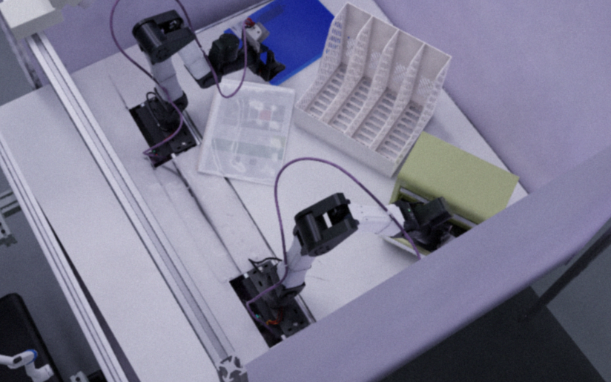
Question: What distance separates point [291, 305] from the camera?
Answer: 1.93 metres

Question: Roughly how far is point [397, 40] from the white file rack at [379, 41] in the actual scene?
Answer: 0.07 metres

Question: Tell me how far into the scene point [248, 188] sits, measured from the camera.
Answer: 2.09 metres

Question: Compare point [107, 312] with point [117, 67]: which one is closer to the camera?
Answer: Point [107, 312]

